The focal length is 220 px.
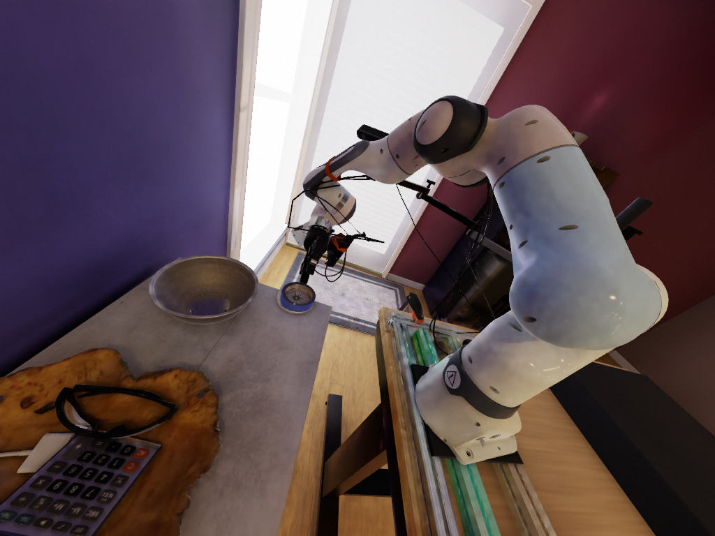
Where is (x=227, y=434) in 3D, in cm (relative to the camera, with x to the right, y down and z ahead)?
(-21.2, 27.2, 35.5)

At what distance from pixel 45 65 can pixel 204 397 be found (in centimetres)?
48.4

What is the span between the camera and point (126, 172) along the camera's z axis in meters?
0.415

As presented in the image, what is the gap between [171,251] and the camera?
61.1 centimetres

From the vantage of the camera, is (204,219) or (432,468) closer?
(432,468)

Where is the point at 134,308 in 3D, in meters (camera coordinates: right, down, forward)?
(-0.465, 0.085, 0.453)

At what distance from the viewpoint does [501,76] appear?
1.387 metres

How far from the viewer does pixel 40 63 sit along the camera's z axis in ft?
0.875

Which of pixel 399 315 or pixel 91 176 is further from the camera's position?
pixel 399 315

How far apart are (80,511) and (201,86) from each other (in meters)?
0.755

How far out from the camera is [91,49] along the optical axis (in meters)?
0.308

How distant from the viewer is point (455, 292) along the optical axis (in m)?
1.852

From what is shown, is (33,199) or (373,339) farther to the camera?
(373,339)

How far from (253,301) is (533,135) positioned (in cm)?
64.6

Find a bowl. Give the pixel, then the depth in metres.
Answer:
[214,278], 0.558 metres

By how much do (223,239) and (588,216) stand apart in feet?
3.415

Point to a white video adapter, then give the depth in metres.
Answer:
[35, 457], 0.261 metres

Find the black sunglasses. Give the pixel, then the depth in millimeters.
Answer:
(76, 419), 292 millimeters

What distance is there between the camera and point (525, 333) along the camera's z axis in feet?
1.086

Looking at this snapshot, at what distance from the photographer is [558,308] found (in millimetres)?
211
